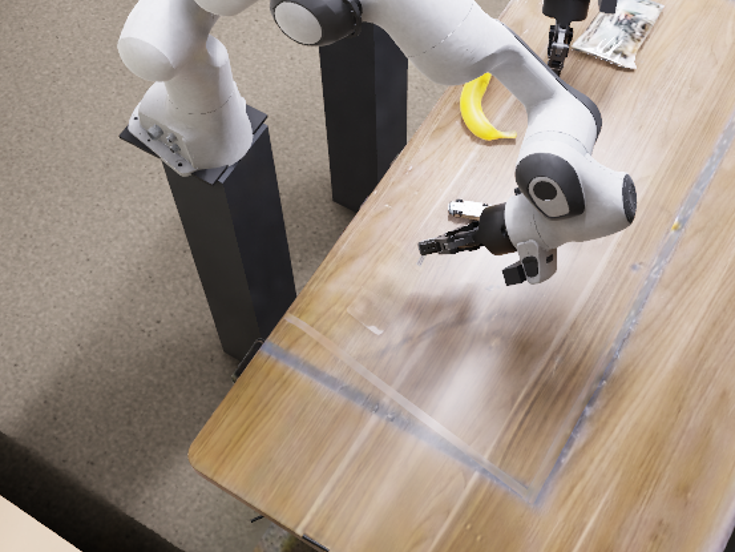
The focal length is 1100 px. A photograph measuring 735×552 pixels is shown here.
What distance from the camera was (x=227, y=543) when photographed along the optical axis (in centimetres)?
246.8

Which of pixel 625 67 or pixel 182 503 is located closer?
pixel 625 67

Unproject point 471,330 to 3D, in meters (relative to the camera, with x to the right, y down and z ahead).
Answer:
(0.163, 0.085, 1.739)

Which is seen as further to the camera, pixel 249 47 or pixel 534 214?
pixel 249 47

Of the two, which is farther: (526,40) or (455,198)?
(526,40)

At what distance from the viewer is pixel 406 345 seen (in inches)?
68.10

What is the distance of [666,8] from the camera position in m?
2.04

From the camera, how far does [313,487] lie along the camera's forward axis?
162.6 cm

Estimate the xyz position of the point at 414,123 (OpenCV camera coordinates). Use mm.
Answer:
(127, -416, 2993)

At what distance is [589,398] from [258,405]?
502mm

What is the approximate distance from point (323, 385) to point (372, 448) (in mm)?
127

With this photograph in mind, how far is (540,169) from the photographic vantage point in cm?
146.3

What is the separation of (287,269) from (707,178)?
3.019ft

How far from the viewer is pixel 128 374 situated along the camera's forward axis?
8.737ft

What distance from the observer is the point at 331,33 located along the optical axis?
135.7 cm

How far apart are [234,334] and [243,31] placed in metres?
1.05

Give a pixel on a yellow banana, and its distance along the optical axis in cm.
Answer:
(472,117), 189.1 cm

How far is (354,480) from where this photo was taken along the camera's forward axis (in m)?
1.63
